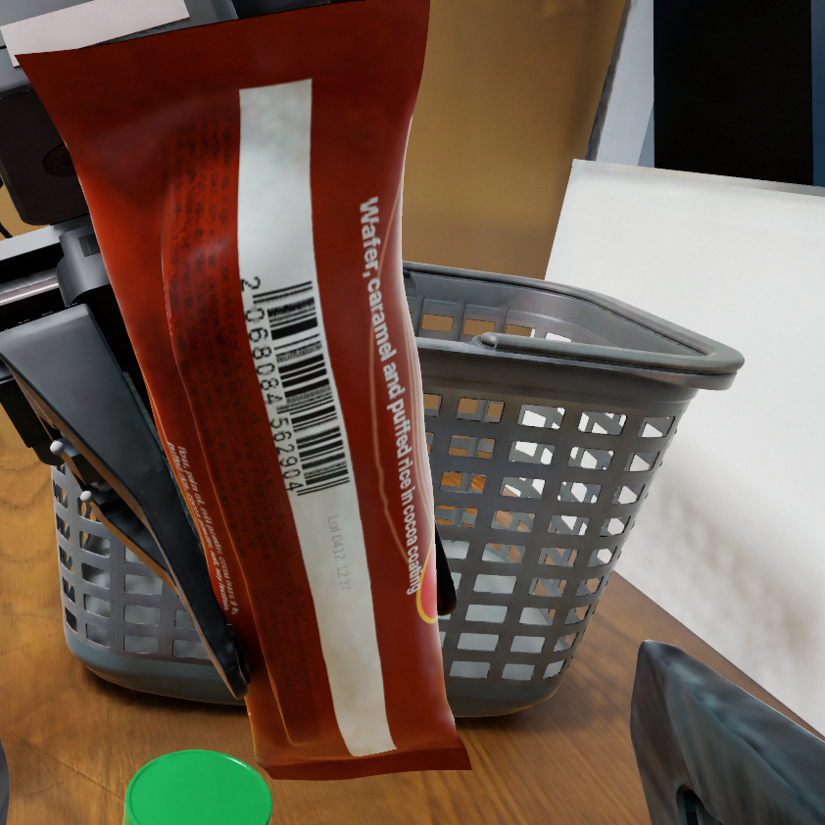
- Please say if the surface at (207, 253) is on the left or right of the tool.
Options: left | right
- left
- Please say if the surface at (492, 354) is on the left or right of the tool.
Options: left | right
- right
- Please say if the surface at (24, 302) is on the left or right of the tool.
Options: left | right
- left
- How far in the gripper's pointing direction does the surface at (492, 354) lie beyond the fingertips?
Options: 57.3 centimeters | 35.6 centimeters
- 35.6 centimeters
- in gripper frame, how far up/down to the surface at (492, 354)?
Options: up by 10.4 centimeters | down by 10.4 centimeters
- down by 10.4 centimeters
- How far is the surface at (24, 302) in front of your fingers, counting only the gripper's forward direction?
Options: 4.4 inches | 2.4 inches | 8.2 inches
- 4.4 inches
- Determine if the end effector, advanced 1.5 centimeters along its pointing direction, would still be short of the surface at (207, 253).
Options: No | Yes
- Yes
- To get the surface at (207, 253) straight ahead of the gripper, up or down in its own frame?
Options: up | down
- up
